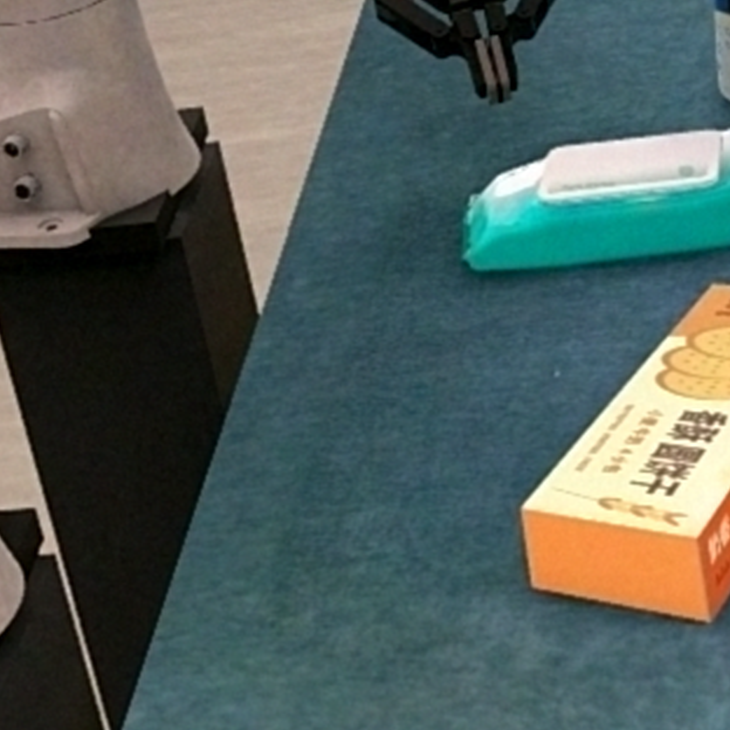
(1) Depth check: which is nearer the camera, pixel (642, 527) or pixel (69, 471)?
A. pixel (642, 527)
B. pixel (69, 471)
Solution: A.
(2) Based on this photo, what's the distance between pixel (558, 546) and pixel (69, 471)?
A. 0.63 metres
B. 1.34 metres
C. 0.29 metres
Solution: A.
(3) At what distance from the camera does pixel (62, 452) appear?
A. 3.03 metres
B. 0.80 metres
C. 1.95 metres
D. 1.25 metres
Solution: C.
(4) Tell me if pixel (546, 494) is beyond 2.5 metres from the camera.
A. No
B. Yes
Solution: A.
